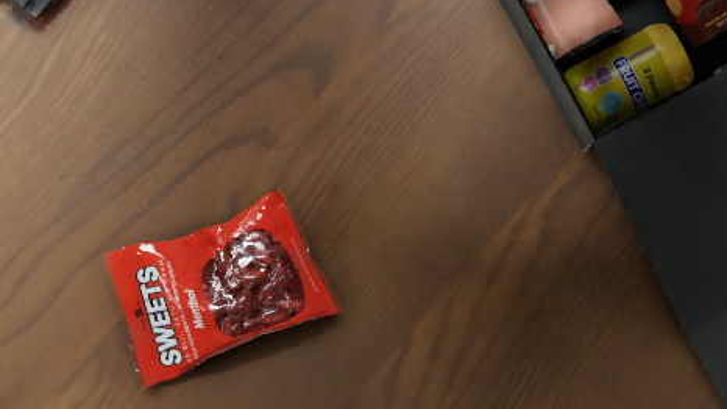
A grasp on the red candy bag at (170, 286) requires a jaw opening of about 10 centimetres.
